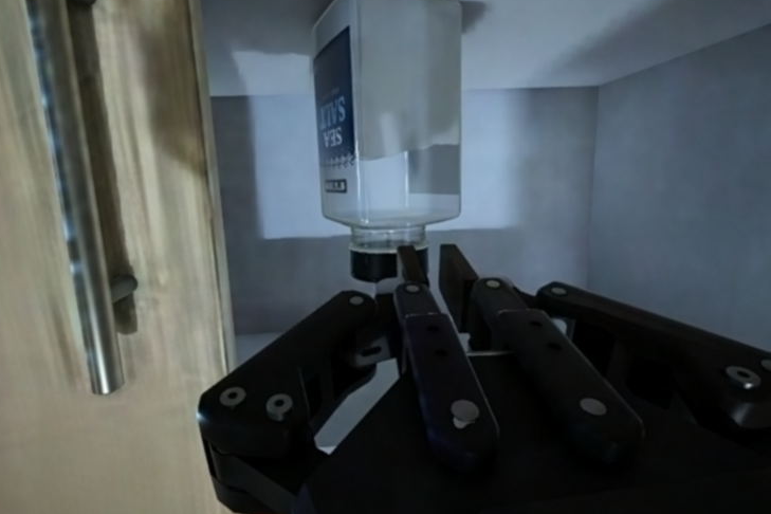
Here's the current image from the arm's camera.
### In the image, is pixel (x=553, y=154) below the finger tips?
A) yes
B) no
B)

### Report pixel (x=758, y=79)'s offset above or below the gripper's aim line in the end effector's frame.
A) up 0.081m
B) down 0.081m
A)

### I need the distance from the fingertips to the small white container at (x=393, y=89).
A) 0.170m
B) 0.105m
B)

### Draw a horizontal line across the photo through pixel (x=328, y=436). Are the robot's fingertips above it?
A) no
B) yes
B)

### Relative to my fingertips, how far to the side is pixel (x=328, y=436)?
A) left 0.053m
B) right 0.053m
A)

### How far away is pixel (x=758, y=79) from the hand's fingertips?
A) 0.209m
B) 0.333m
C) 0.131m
B)

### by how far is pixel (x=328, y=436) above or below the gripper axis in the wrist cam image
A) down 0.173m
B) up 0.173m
A)

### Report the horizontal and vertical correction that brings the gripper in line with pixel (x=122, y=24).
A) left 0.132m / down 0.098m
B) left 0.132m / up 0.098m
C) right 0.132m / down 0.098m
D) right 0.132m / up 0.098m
B)

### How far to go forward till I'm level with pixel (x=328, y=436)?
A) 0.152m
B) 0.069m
B)

